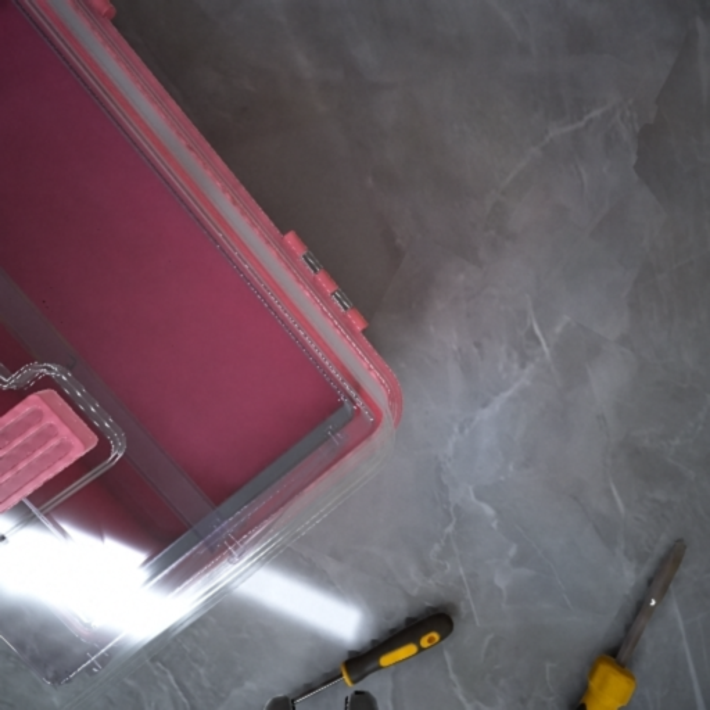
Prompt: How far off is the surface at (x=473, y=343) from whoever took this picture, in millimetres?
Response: 268

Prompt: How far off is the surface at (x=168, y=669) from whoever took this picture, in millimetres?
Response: 273

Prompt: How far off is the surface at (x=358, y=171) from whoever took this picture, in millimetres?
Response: 255

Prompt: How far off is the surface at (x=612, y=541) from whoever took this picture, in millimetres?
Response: 284

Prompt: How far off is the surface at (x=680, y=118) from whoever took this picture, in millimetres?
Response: 264

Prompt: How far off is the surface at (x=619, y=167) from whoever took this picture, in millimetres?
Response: 264

